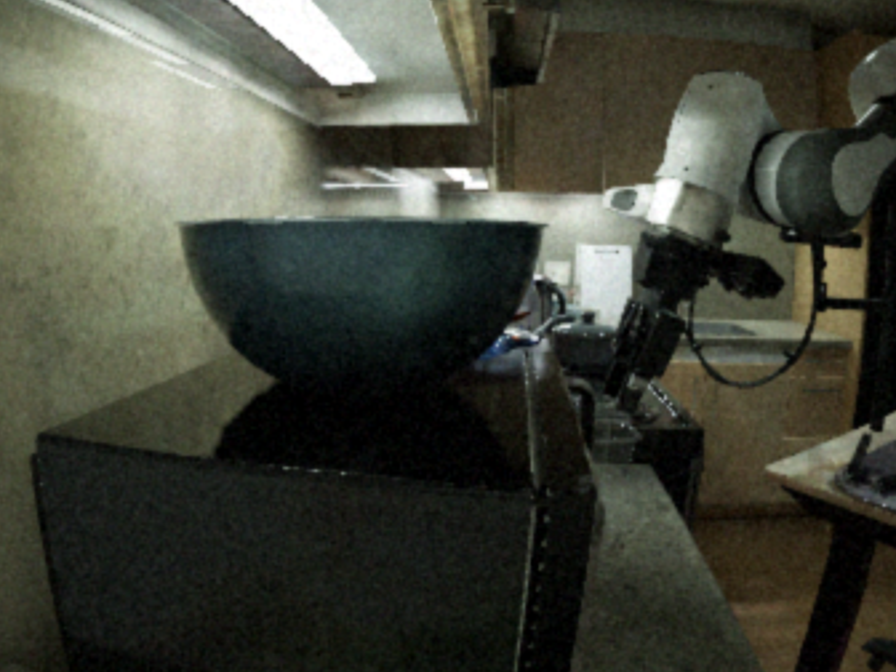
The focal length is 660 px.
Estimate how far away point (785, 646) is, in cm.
163.2
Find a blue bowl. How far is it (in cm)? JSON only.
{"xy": [356, 270], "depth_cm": 39.1}
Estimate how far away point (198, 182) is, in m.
0.69
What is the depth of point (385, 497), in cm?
32.0
